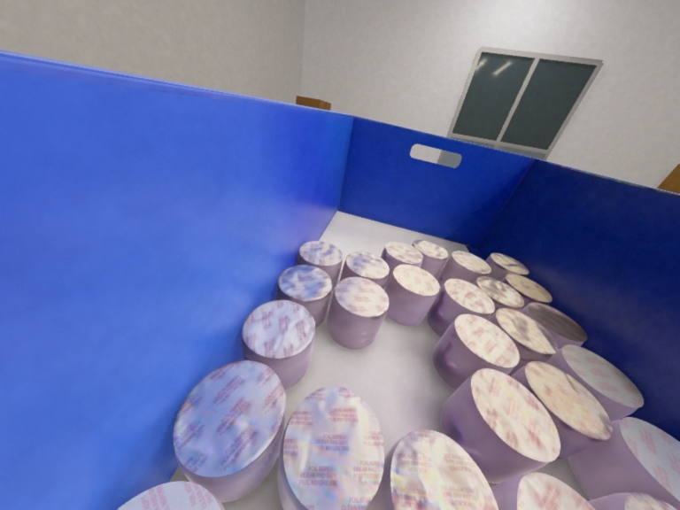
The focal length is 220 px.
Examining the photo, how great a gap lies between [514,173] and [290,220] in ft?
1.627

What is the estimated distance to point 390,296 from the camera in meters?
0.289

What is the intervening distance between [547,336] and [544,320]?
33 millimetres

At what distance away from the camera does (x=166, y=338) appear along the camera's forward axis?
111mm

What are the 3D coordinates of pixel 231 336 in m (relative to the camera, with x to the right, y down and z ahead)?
(-0.088, 0.066, 0.178)

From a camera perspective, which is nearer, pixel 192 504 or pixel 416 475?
pixel 192 504

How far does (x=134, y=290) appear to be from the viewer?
8.8 centimetres

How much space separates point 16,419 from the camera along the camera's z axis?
63 millimetres

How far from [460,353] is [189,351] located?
0.747 feet

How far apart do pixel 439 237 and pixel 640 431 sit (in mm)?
431

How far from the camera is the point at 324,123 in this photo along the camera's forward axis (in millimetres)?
279

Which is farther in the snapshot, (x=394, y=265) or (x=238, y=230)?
(x=394, y=265)

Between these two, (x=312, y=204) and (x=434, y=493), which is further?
(x=312, y=204)

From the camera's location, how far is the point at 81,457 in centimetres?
8.4

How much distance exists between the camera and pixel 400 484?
4.80 inches

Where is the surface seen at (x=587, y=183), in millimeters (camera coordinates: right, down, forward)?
(363, -105, 323)

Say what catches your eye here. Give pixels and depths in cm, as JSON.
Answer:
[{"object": "sealed jar", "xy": [413, 305], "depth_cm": 27.1}]

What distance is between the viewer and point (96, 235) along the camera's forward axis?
0.071 metres
